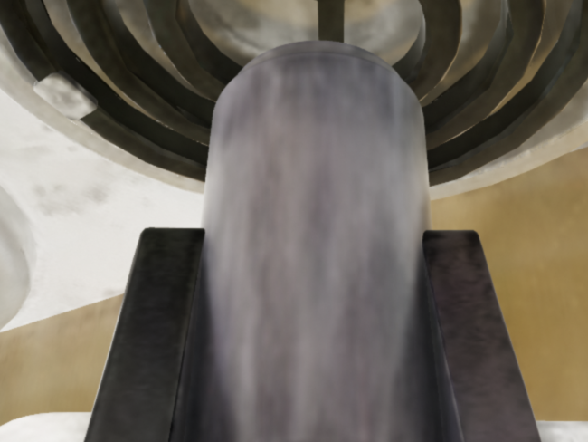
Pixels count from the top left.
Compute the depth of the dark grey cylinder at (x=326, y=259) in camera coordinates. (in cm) 8.1 cm
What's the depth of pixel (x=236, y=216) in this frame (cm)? 8.7 cm
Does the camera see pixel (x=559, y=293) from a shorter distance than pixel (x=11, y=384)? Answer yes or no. yes
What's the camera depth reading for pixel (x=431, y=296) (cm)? 8.2 cm
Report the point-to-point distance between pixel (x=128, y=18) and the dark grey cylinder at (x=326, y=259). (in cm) 7.6 cm
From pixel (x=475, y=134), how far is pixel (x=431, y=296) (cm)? 7.5 cm
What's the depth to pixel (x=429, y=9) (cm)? 12.1 cm
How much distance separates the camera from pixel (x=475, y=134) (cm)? 15.1 cm
